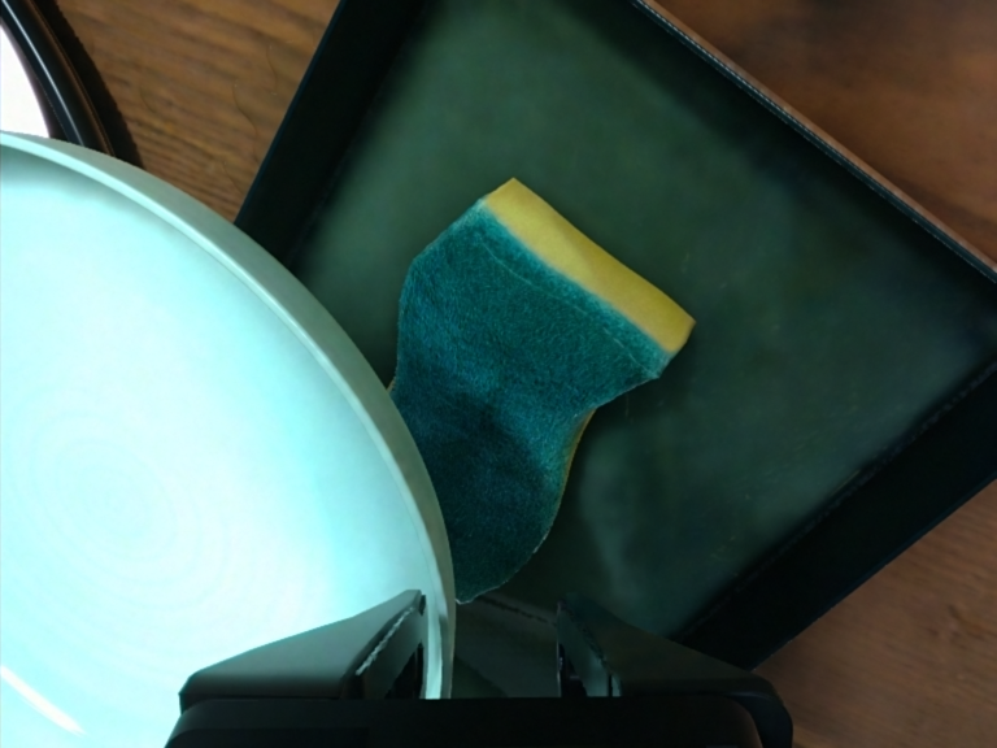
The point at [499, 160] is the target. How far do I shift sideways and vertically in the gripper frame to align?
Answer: In the tool frame, pointing the fingers straight at the point at [499, 160] calls for a shift of 1 millimeter to the right and 81 millimeters up.
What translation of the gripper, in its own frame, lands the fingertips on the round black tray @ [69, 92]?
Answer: The gripper should go 127 millimeters to the left, 97 millimeters up and 137 millimeters forward.
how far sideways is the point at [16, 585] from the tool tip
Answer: My estimate is 124 millimeters to the left.
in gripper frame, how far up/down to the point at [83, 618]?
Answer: The up/down move of the end effector in its own frame that lines it up with the point at [83, 618] is 29 millimeters down.
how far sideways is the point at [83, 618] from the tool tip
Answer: My estimate is 105 millimeters to the left.
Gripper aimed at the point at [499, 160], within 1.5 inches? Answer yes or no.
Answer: No.
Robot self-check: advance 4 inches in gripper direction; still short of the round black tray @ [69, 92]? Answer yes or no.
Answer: Yes.
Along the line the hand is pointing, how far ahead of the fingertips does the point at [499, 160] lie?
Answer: Close to 104 millimeters.
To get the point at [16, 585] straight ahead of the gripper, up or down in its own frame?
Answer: To aim directly at the point at [16, 585], the end effector must shift, in its own frame, down.
